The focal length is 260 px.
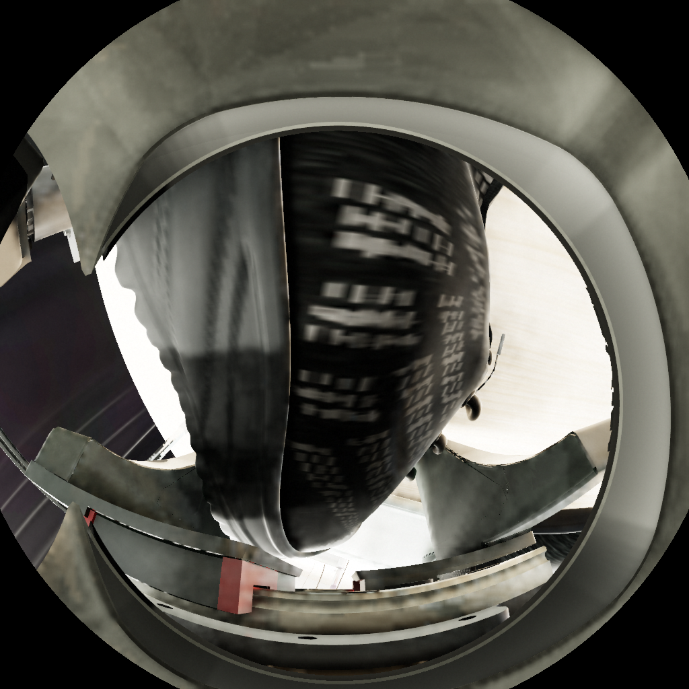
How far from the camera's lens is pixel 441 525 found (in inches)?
3.51

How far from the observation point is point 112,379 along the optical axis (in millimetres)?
905

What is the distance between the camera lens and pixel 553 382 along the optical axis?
0.109 m

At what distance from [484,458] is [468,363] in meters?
0.033

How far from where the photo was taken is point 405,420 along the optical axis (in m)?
0.063

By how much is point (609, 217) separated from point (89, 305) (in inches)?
52.69

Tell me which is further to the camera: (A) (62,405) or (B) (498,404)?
(A) (62,405)

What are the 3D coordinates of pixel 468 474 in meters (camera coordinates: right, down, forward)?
(0.041, 0.043, 0.073)

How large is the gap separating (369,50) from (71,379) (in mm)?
1340

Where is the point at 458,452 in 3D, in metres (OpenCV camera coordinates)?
(0.042, 0.040, 0.086)

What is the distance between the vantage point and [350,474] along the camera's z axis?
0.063 meters

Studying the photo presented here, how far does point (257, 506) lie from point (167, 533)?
45 mm

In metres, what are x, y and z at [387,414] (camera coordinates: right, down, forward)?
(0.010, 0.016, 0.057)

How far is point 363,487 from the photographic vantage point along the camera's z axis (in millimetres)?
68

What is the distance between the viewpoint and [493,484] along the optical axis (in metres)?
0.059

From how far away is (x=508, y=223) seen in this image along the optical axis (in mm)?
86

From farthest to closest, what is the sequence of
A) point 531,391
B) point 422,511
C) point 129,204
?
1. point 422,511
2. point 531,391
3. point 129,204

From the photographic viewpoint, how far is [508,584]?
2.1 centimetres

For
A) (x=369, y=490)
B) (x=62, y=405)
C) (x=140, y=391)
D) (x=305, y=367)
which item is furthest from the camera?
(x=62, y=405)

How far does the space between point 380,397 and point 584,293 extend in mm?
113

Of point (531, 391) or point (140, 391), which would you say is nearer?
point (531, 391)

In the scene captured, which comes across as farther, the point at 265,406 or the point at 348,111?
the point at 265,406

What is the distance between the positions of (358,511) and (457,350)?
61 mm
